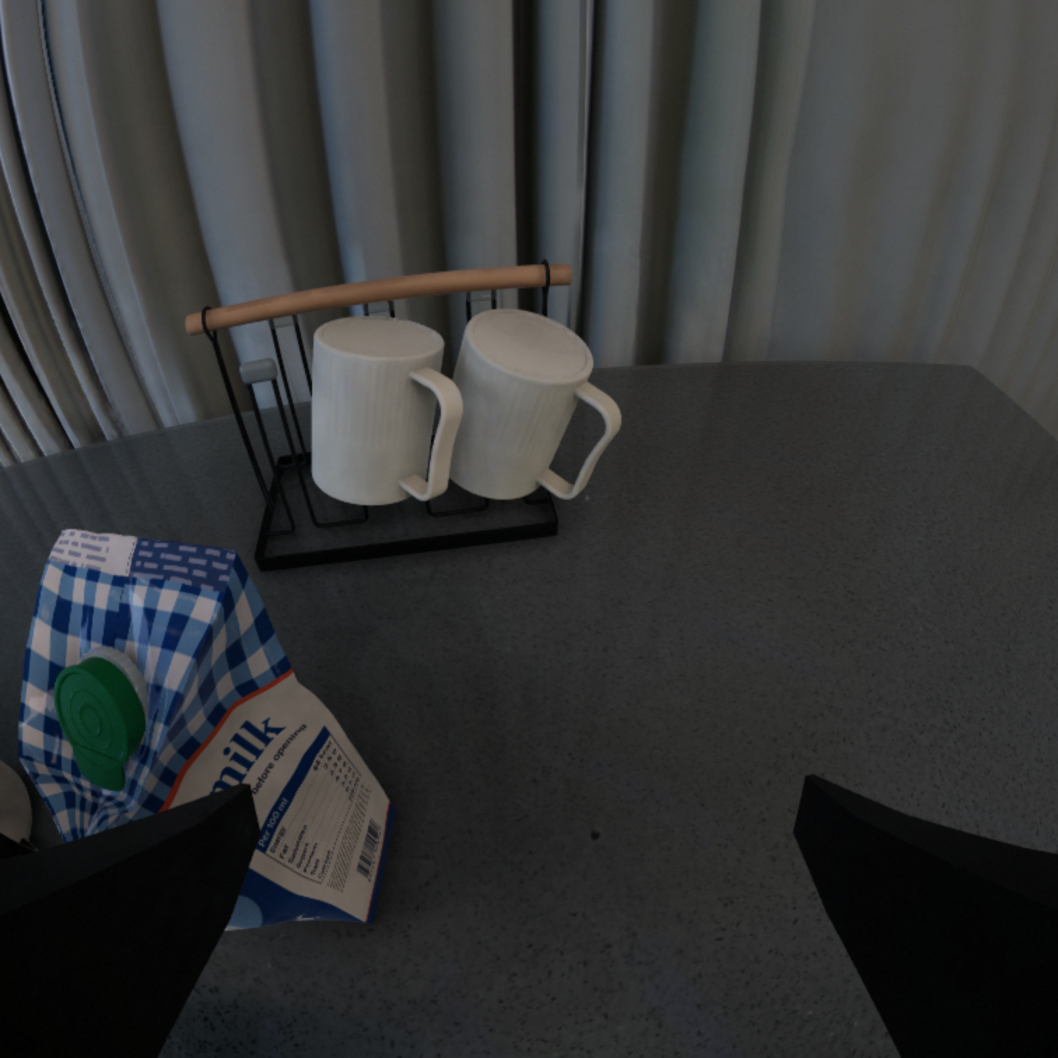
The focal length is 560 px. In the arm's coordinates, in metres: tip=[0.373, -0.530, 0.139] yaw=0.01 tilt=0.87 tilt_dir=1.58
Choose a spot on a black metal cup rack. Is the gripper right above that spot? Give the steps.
Black metal cup rack: at (322, 298)
Spot straight below the gripper: (527, 931)
Error right in the picture ≈ -0.124 m
Error up in the picture ≈ 0.301 m
Picture right, in the arm's axes = (cos(yaw), sin(yaw)) = (cos(0.01), sin(0.01)) = (1.000, 0.010)
Picture up, in the arm's axes = (-sin(yaw), cos(yaw)) = (-0.010, 1.000)
Move = error right × picture right + error up × picture up = -0.124 × (1.000, 0.010) + 0.301 × (-0.010, 1.000) = (-0.127, 0.300) m
Target = tip + move = (0.373, -0.530) + (-0.127, 0.300) = (0.246, -0.230) m
Length of the move = √((-0.127)² + 0.300²) = 0.326 m
Lined up (within 0.02 m)? 0.326 ≥ 0.02, so no
